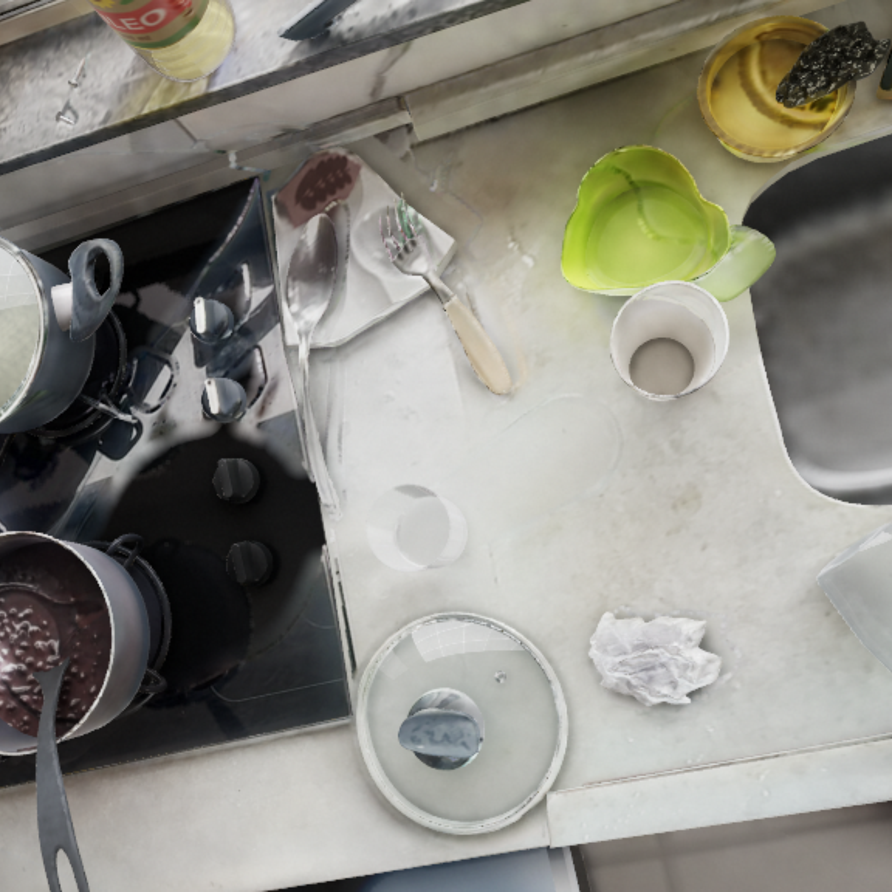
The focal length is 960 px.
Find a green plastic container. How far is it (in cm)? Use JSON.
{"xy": [632, 214], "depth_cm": 78.6}
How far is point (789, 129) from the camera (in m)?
0.74
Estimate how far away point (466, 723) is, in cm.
71.1
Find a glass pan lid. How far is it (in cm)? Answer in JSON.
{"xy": [485, 714], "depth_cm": 74.0}
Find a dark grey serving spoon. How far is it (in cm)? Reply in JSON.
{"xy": [51, 833], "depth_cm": 65.2}
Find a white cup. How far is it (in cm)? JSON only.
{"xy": [683, 353], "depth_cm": 76.2}
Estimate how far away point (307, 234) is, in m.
0.83
